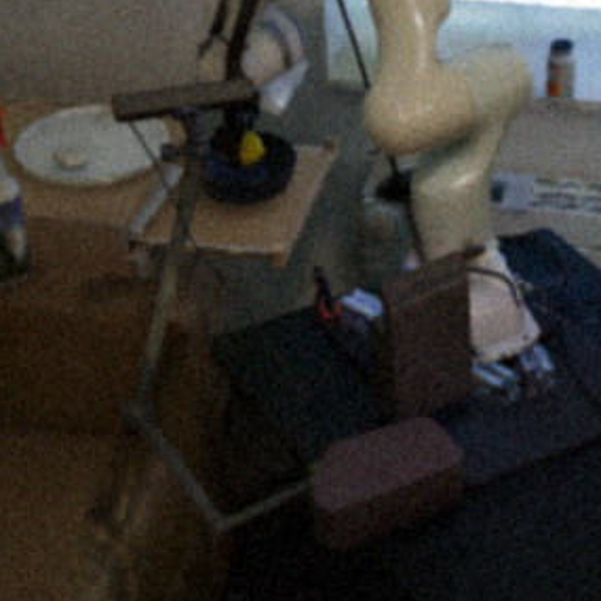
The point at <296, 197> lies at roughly 2.94 m from the camera.
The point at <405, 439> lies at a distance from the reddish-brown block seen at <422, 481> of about 0.08 m.
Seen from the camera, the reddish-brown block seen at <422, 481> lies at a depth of 2.11 m.
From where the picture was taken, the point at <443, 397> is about 2.23 m away.
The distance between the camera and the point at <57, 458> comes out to 2.77 m.
